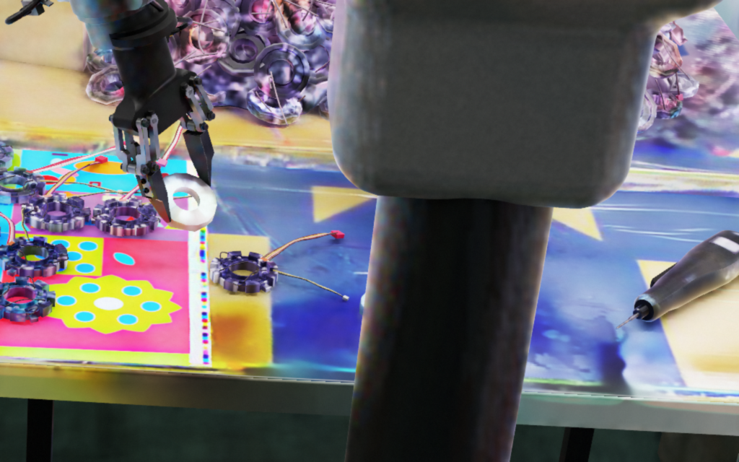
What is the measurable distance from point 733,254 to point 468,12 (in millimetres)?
703

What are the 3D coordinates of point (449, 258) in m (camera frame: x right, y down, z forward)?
(0.057, 0.020, 1.353)

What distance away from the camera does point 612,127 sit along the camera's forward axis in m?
1.300

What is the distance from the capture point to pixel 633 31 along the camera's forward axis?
4.142ft

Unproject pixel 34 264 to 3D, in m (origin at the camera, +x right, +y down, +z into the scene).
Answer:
(-0.308, 0.031, 1.747)

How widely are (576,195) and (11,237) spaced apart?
66.0 centimetres

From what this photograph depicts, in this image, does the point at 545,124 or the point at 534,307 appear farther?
the point at 534,307

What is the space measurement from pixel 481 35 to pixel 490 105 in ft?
0.171

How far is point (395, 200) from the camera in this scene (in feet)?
4.471

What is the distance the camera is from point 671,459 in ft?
9.126

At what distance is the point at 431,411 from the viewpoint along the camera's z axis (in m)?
1.415

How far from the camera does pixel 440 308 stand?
4.506 feet

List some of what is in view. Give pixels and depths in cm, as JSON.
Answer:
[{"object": "faceted ring", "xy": [189, 182], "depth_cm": 178.5}, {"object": "dark grey electric screwdriver", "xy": [667, 289], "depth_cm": 178.8}]

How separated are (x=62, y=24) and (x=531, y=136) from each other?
91.2 cm

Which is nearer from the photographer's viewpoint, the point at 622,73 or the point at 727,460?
the point at 622,73

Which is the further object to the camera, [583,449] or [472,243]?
[583,449]

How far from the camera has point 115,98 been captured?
202.7cm

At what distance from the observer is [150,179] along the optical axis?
171.6 centimetres
